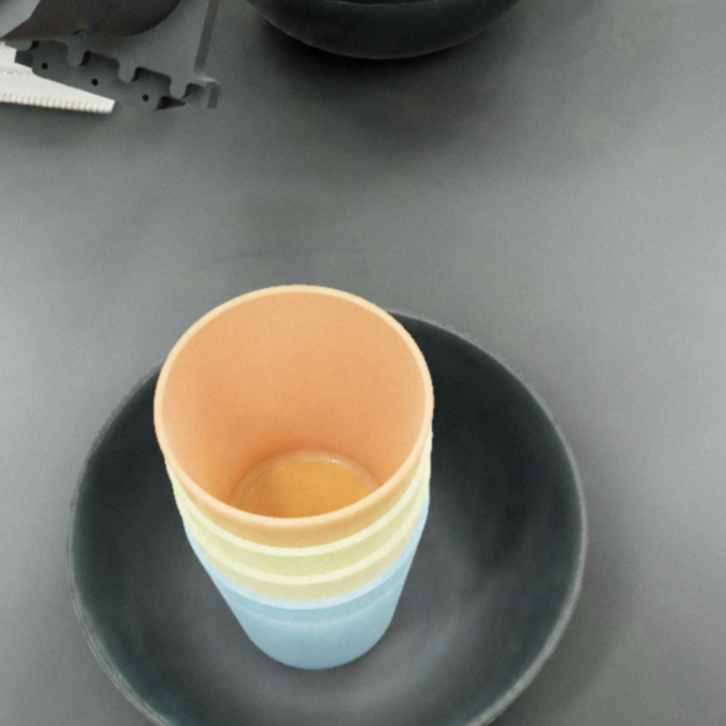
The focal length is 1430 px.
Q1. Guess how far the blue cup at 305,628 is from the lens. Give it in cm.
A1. 44.9 cm

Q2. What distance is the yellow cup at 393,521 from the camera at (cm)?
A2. 40.4 cm

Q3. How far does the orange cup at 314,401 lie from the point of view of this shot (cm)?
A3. 46.1 cm

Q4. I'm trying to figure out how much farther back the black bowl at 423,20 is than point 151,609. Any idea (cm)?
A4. 10.2 cm

